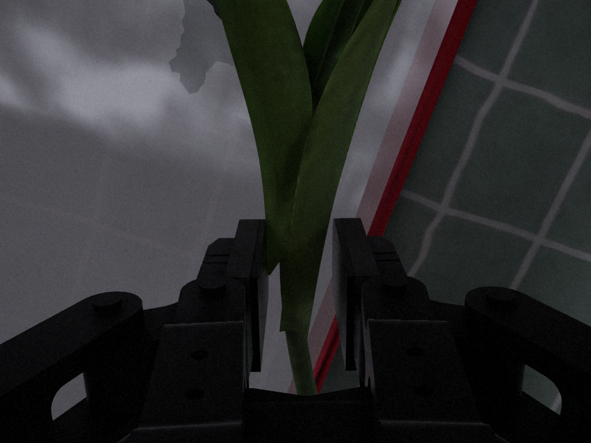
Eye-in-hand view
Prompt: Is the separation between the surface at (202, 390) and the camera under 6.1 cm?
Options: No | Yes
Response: No

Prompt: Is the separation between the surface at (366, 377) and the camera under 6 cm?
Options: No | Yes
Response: No

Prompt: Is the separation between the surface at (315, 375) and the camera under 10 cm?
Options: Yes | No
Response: No

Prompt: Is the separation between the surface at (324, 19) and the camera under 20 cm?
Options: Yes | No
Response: Yes

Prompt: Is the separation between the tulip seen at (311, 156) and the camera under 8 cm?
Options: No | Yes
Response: No

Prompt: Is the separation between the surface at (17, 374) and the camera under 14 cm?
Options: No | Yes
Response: Yes

